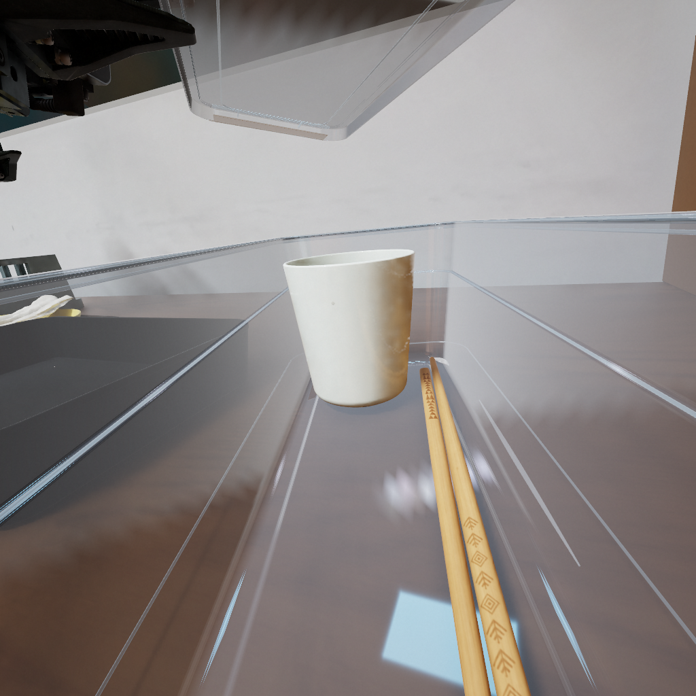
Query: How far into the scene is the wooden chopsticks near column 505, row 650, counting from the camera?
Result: 0.087 m.
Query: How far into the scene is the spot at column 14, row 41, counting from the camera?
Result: 0.166 m.
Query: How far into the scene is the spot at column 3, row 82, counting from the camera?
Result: 0.170 m.
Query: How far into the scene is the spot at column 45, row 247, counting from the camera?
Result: 0.881 m.
